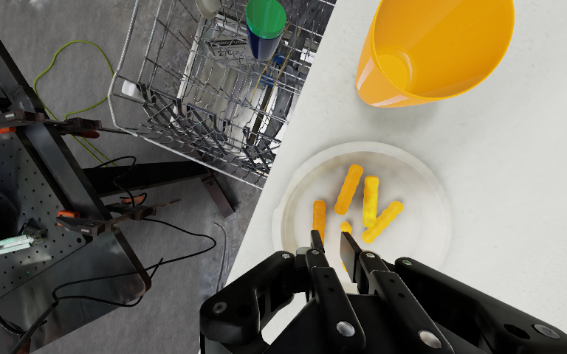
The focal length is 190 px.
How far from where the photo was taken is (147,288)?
0.390 m

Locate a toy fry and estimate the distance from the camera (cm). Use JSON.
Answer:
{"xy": [370, 199], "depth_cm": 19.2}

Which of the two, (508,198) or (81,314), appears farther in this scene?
(81,314)

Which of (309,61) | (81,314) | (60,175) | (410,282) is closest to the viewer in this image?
(410,282)

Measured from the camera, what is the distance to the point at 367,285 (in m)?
0.113

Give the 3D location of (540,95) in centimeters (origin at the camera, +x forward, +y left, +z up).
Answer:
(18.0, -24.3, 7.7)

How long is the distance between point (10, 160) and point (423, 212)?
0.694 meters

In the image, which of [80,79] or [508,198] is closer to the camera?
[508,198]

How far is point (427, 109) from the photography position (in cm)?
18.8

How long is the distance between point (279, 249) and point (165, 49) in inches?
52.23

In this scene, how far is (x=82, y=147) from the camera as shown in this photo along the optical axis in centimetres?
115.2

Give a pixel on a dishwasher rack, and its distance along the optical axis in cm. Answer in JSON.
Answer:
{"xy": [234, 49], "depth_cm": 59.8}

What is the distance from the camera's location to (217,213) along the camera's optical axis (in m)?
1.145

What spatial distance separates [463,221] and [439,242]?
1.62 inches

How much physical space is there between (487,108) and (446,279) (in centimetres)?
18.9

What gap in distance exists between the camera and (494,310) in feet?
0.247

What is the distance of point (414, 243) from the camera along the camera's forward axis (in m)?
0.203

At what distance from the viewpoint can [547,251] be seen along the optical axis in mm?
197

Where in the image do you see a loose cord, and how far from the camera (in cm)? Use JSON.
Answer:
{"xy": [53, 296], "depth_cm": 33.5}

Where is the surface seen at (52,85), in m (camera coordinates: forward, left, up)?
(1.118, 1.361, 0.540)
